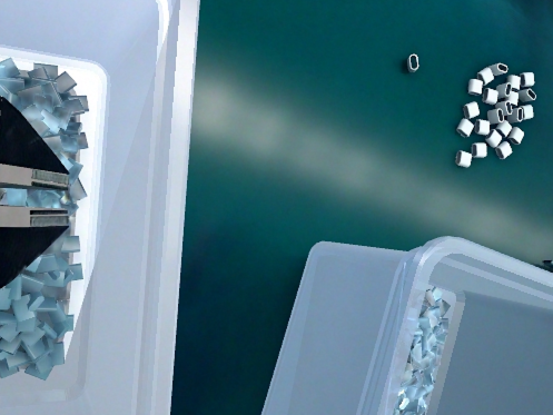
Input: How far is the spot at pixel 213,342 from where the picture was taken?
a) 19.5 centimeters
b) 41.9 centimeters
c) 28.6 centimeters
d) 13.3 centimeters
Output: c
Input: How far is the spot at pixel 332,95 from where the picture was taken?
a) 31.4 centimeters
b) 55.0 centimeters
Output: a
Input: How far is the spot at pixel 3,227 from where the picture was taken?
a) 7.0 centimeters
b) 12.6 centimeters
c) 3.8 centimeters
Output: b
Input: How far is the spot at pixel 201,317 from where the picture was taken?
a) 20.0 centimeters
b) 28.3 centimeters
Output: b
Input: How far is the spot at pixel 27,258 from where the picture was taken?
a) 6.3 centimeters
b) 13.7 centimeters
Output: b
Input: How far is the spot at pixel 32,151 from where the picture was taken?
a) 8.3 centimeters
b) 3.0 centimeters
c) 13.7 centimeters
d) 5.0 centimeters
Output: c
